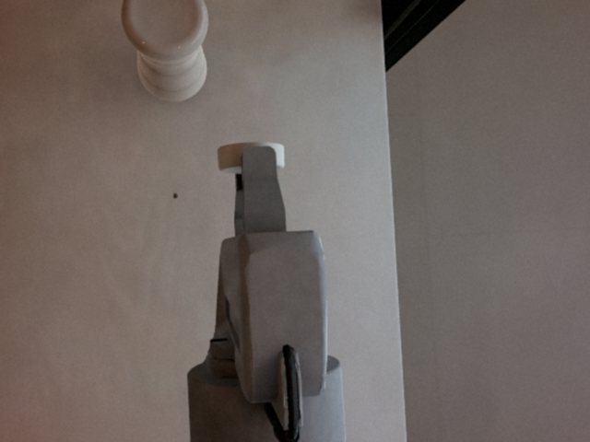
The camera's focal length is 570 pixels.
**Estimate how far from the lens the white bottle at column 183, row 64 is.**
Approximately 18.9 in

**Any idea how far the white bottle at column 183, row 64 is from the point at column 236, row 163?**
Approximately 8.0 in

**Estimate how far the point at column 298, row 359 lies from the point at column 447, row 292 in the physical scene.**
Approximately 48.2 in

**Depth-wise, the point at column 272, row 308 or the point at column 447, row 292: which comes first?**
The point at column 272, row 308

